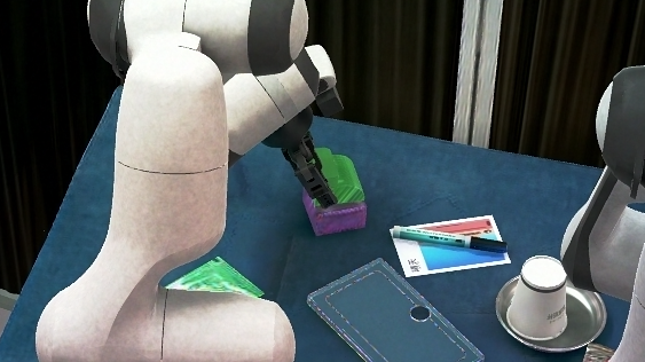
longest extent of the white cup at <540, 291> - 0.10 meters
breadth of the white cup at <540, 291> - 0.06 meters
depth at the marker at <422, 237> - 2.80 meters
